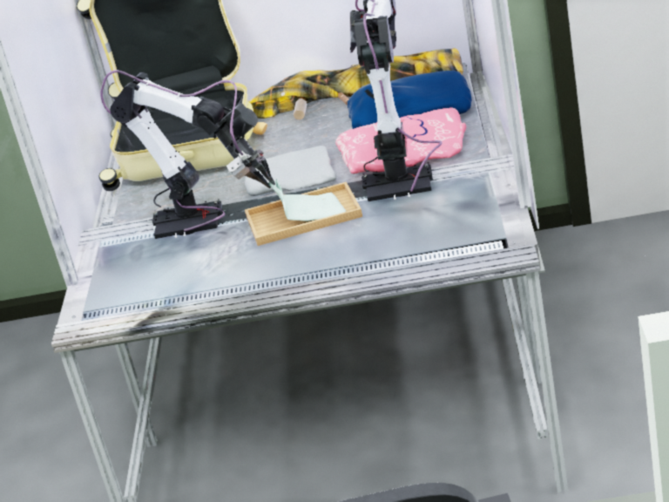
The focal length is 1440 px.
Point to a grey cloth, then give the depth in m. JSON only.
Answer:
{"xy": [289, 174], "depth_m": 4.245}

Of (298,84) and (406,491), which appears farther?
(298,84)

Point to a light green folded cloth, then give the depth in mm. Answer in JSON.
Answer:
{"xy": [300, 204], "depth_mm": 4010}

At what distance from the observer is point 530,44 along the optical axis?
4.933 meters

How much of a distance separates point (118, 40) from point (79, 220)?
717mm

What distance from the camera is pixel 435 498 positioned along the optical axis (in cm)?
240.1

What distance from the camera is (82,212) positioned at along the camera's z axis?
4261 mm

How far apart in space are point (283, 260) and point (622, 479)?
112.5 centimetres

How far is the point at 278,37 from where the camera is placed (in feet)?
15.564

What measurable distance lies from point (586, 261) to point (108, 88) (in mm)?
1730

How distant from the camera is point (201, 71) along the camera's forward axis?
4651 mm

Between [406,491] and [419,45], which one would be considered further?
[419,45]

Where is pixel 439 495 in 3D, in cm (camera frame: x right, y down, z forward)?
(17.4, 40.6, 239.8)

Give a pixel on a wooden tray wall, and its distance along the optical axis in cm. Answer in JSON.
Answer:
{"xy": [346, 214], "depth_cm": 395.1}

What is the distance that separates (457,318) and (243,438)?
0.858m

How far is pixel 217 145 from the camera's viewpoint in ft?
14.214

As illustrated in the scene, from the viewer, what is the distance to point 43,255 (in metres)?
5.316

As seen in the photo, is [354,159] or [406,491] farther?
[354,159]

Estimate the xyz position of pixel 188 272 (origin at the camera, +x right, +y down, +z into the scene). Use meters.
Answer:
(-0.392, 0.057, 3.883)

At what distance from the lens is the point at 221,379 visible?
15.721ft
